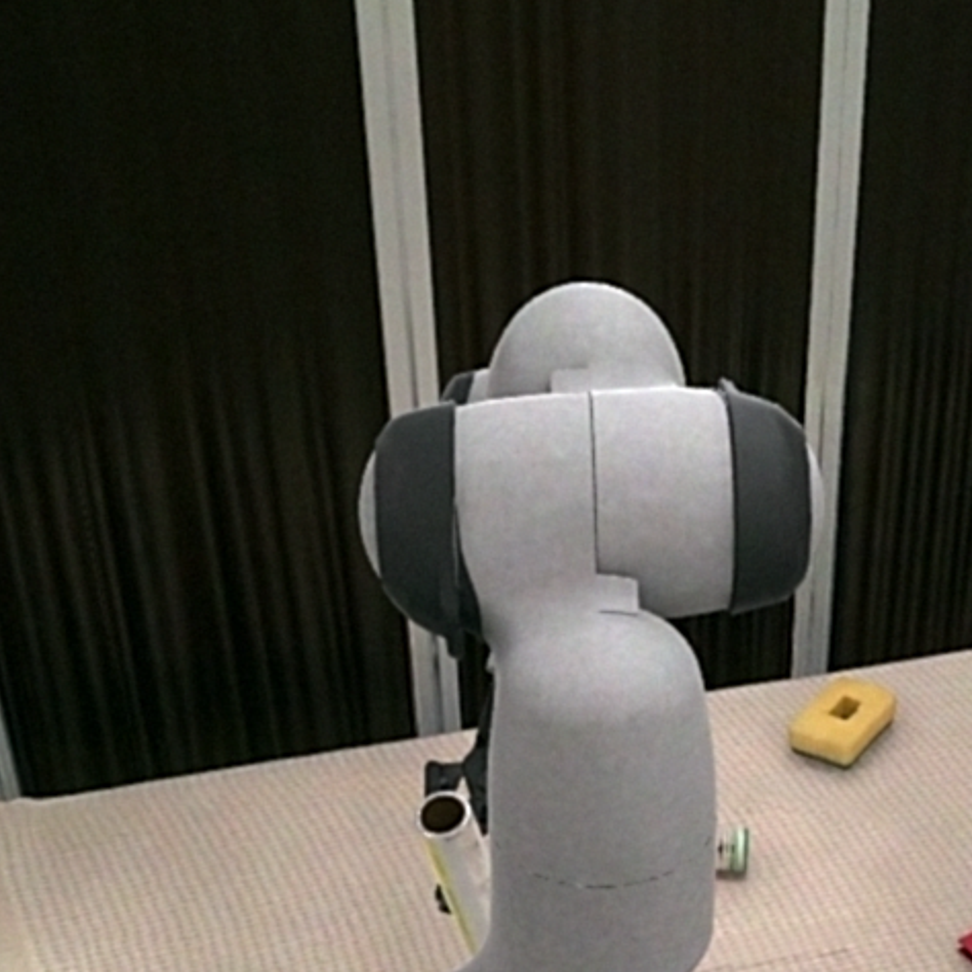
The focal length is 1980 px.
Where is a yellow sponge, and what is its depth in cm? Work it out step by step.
Pixel: (825, 733)
Edges: (816, 697), (869, 746)
Span in pixels = sqrt((869 - 816)^2 + (746 - 697)^2) = 72 px
Actual span ≈ 7.4 cm
Distance = focal length * actual span / span in pixels = 1980 * 7.4 / 72 = 203.5 cm
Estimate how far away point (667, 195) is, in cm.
205.4
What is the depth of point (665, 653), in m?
0.888
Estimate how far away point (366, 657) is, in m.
2.196
